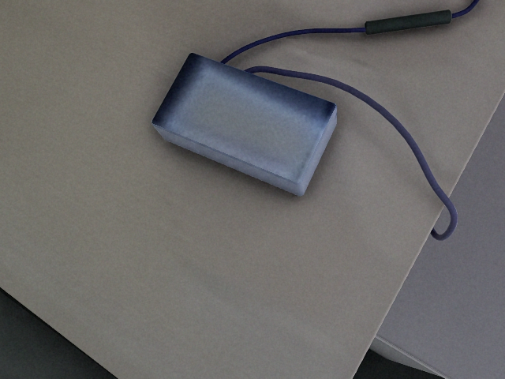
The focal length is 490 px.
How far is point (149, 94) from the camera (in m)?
0.358
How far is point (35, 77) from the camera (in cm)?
37.9
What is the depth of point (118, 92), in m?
0.363
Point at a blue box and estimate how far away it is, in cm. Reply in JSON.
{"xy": [289, 127], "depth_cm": 30.1}
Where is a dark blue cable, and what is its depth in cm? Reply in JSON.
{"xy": [443, 20], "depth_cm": 33.1}
